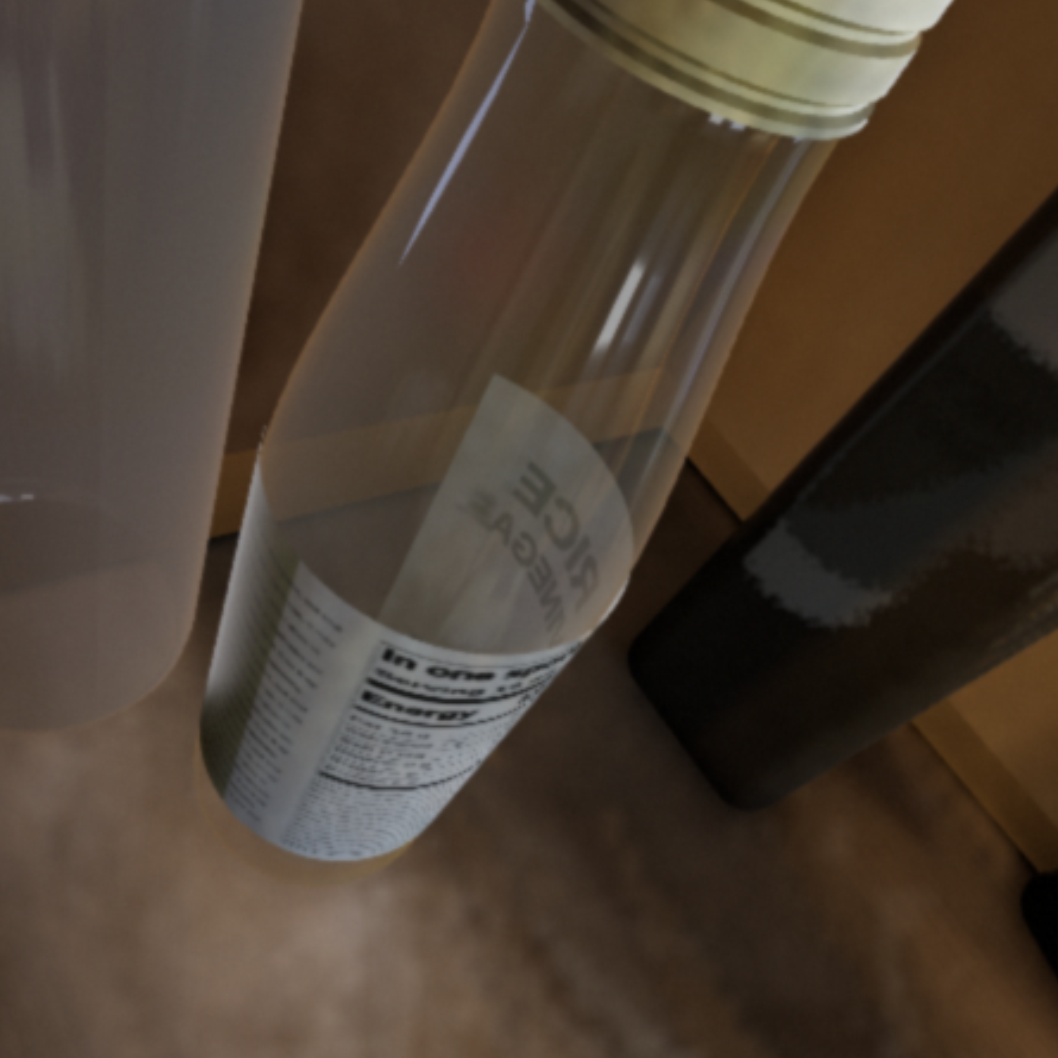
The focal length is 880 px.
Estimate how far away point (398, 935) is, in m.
0.19
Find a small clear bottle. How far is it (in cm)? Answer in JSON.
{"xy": [493, 471], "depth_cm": 8.9}
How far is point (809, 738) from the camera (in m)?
0.20
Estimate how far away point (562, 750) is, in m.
0.23
